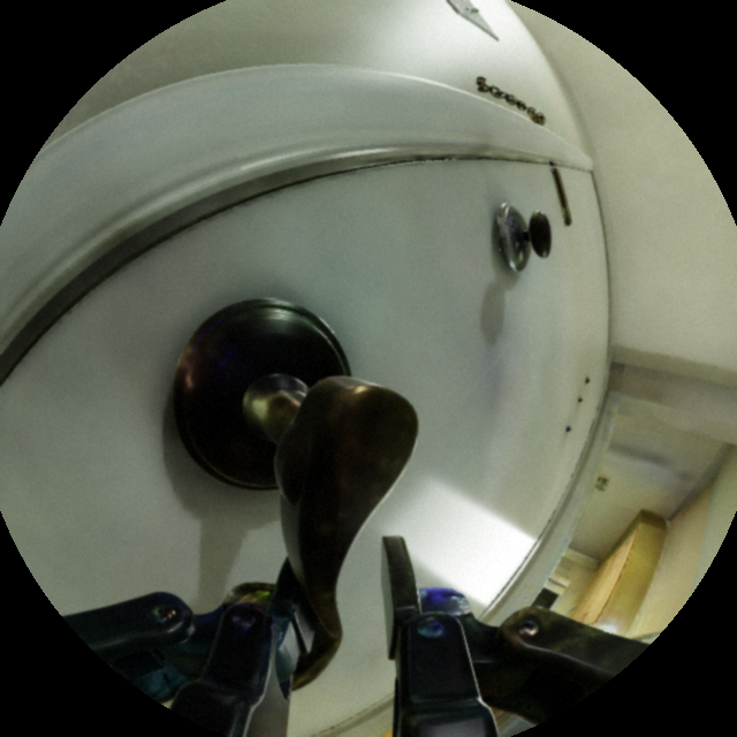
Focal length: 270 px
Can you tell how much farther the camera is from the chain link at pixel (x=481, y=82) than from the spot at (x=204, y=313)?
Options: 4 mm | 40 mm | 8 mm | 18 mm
40 mm
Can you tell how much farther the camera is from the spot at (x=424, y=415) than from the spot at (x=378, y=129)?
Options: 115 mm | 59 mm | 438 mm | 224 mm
59 mm
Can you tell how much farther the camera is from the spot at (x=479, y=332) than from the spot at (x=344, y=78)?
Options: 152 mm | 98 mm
98 mm
